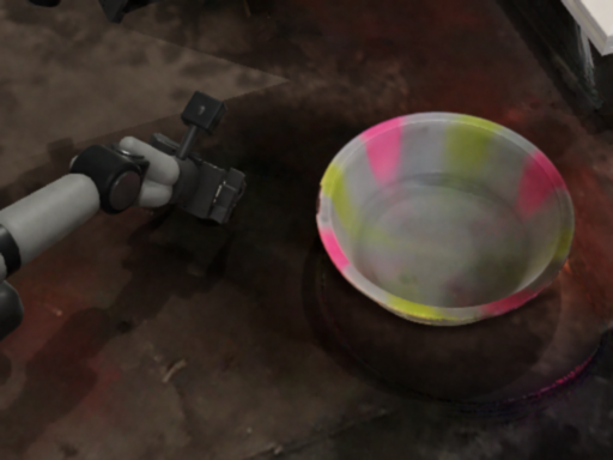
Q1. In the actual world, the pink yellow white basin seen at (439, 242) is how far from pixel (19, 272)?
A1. 55 cm

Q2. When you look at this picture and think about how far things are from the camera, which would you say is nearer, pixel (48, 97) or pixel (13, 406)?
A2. pixel (13, 406)

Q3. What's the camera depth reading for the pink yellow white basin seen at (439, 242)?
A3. 156 cm

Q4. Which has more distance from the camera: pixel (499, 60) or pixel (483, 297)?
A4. pixel (499, 60)

